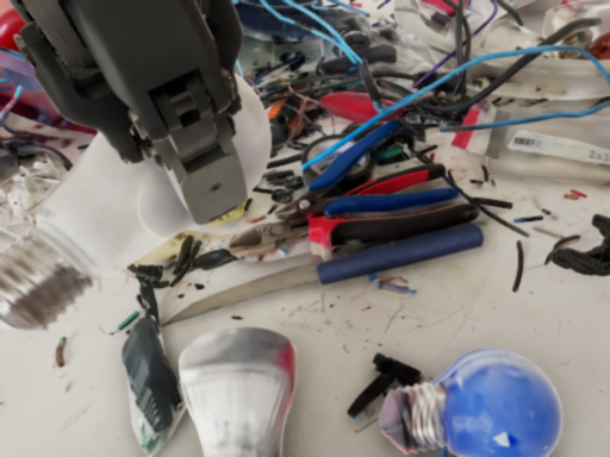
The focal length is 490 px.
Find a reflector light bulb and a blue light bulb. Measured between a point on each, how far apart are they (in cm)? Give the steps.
Reflector light bulb: pixel (217, 368), depth ≈ 20.1 cm
Blue light bulb: pixel (498, 398), depth ≈ 18.5 cm
Offset across the image ≈ 10.9 cm
Depth offset = 20.1 − 18.5 = 1.6 cm
Straight-line distance = √(offset across the image² + depth offset²) = √(10.9² + 1.6²) = 11.0 cm
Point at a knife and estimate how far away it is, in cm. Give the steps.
Pixel: (374, 262)
Edges: (184, 308), (483, 233)
Size in the image = √((483 − 184)² + (308 − 233)²) = 308 px
True size ≈ 18.4 cm
Distance = focal length × true size ÷ size in the image = 490 × 18.4 ÷ 308 = 29.3 cm
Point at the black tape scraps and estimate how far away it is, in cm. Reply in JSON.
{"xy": [415, 376], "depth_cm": 23.4}
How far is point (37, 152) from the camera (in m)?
0.422
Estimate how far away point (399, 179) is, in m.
0.336
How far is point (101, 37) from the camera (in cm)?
9.7
